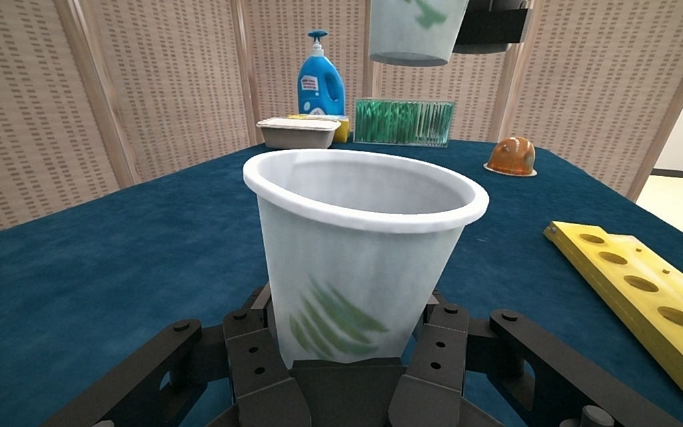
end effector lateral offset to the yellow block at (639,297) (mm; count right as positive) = +197
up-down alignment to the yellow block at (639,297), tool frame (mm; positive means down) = +20
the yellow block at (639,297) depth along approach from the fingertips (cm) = 3
